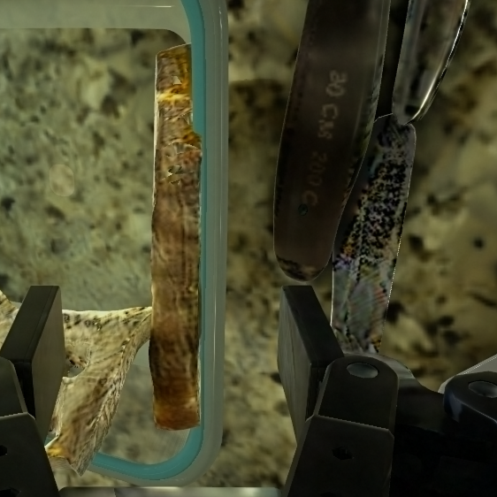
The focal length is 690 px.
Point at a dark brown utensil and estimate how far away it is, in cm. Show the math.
Pixel: (335, 57)
Edges: (282, 128), (367, 146)
Apparent size = sqrt((367 - 282)^2 + (146 - 128)^2) = 87 px
Actual size ≈ 2.6 cm
Depth = focal length * actual size / apparent size = 690 * 2.6 / 87 = 20.6 cm
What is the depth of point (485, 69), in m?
0.195
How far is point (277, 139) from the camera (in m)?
0.226
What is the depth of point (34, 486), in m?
0.080
